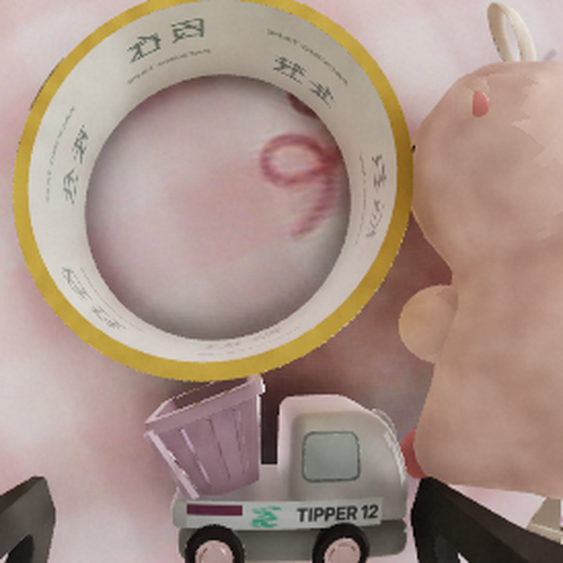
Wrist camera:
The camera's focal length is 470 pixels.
**gripper has to go left to reach the spot at pixel [352, 132]?**
No

**Could you work out the full three-part move from my fingertips to the yellow tape roll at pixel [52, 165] (mm)? Digits only. Count left and down and forward as positive.**
42, -75, 26

**Do you know how far the fingertips are from the spot at pixel [377, 278] (mm)? Digits only.**
61

**Advance the TCP 30 millimetres along its approach direction: would it remain short of the spot at pixel [352, 132]?**
Yes

**how much do i slide the jaws over and up or down so they're lined up on the spot at pixel [72, 161]
(Unit: mm) Digits only. Count left and down as positive.**
42, -75

**Distance from the jaw tips to the spot at pixel [72, 161] along the approach axis (mm)? Digits only.**
38

